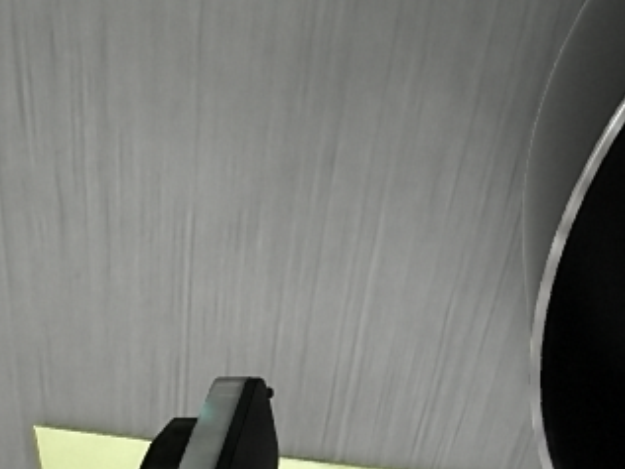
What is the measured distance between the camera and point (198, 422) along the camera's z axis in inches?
4.34

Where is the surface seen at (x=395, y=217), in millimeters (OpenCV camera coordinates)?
(28, -6, 268)

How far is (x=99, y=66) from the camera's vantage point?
0.260 metres

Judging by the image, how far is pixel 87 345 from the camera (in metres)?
0.321

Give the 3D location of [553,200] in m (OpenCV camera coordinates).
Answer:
(0.048, -0.007, 0.154)

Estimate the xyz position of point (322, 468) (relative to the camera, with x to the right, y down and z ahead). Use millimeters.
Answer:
(5, 96, 331)

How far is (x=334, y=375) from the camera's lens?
30.8cm

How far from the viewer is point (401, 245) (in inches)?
10.73

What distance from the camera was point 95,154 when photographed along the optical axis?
0.277m

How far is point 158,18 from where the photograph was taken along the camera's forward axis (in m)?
0.248

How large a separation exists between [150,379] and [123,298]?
38mm

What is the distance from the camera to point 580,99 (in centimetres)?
15.4

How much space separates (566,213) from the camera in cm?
13.7
